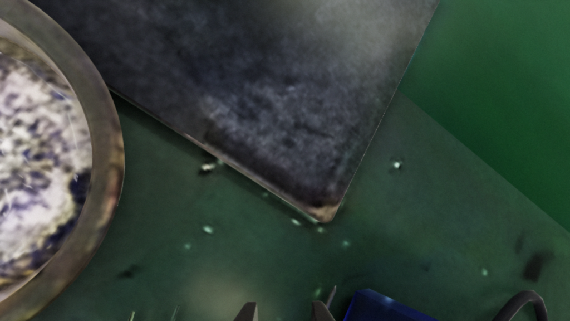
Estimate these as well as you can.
Aligning the claw with the point at 327,91 in the tool frame takes 2 centimeters right and 5 centimeters up.
The horizontal offset in the image from the tool tip to the point at 109,253 is 7 centimeters left.
For alignment with the point at 351,213, the direction of travel is right.
